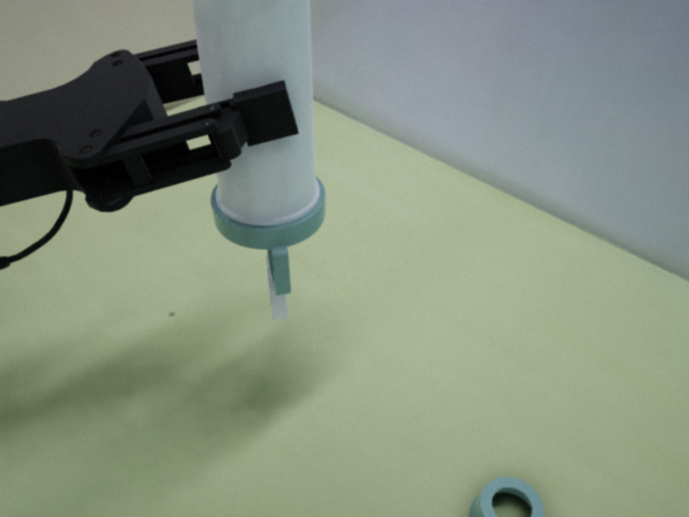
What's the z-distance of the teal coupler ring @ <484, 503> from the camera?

roughly 29.9 centimeters

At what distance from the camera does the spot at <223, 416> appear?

roughly 35.5 centimeters

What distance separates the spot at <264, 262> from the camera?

roughly 45.2 centimeters

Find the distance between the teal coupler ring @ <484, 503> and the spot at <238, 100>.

roughly 21.0 centimeters

